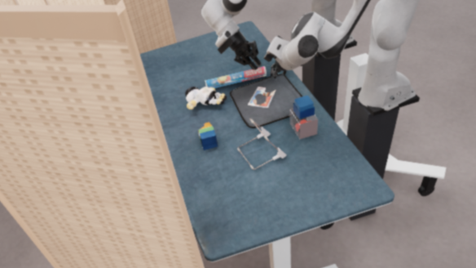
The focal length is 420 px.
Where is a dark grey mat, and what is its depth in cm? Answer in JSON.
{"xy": [288, 97], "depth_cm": 187.0}
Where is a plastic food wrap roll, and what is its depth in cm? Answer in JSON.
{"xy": [235, 80], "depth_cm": 199.1}
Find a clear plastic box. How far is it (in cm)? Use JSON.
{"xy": [307, 127], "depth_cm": 165.9}
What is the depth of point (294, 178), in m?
1.566
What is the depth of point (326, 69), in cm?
213.5
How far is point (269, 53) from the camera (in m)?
1.510
